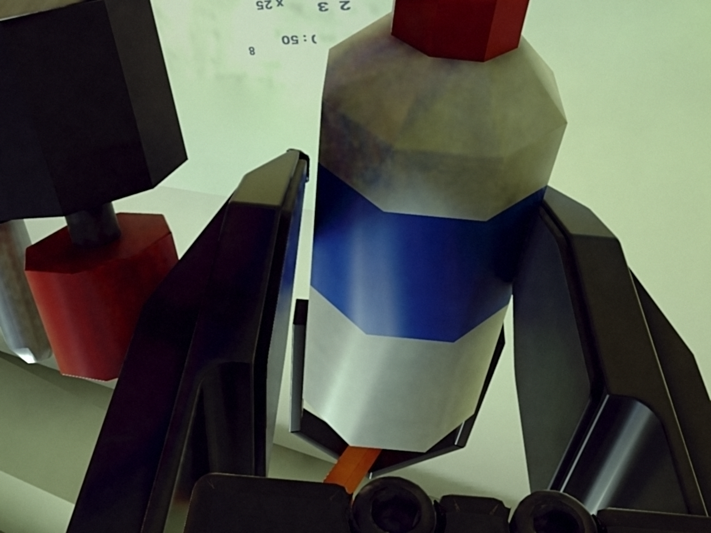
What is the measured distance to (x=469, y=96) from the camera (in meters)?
0.092

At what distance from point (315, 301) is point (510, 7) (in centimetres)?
5.4

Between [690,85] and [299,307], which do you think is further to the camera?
[690,85]

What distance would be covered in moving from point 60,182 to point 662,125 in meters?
1.497

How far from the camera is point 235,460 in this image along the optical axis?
0.287 ft

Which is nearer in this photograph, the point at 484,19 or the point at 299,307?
the point at 484,19

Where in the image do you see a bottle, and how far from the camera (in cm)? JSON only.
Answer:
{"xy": [395, 277], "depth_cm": 10.7}

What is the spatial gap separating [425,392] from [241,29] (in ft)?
6.190

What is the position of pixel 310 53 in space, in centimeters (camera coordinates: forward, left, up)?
(180.5, 10.5, 50.3)

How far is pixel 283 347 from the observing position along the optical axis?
0.104m

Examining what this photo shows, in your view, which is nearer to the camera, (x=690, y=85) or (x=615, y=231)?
(x=690, y=85)

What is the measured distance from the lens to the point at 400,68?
0.094m

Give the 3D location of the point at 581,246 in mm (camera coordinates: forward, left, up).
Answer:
(92, -27, 2)

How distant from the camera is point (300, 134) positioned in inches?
75.90

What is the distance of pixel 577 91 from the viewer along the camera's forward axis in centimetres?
149.8

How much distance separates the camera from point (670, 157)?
57.24 inches

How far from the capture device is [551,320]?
9.4 cm
